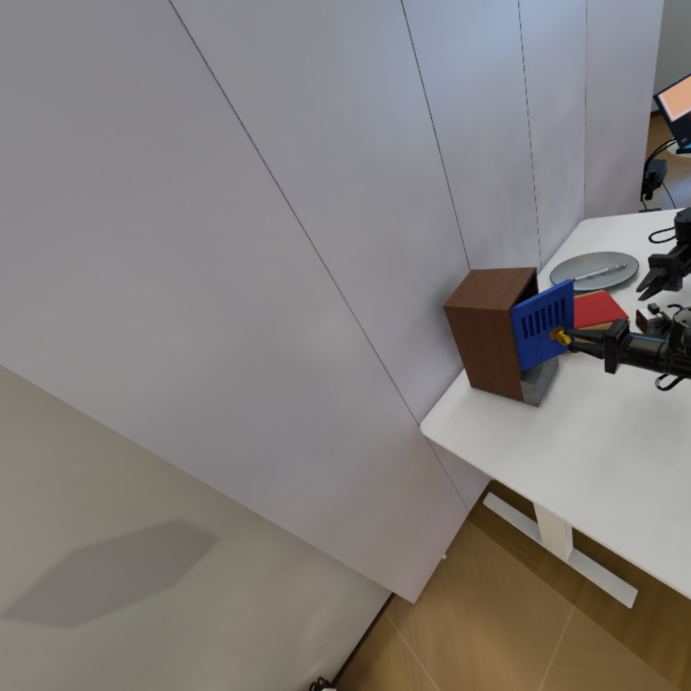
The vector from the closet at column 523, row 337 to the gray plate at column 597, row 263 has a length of 65.3cm.
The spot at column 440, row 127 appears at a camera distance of 61.3cm.
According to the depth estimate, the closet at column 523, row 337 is 60.0cm from the camera.
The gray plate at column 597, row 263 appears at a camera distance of 94.0cm.
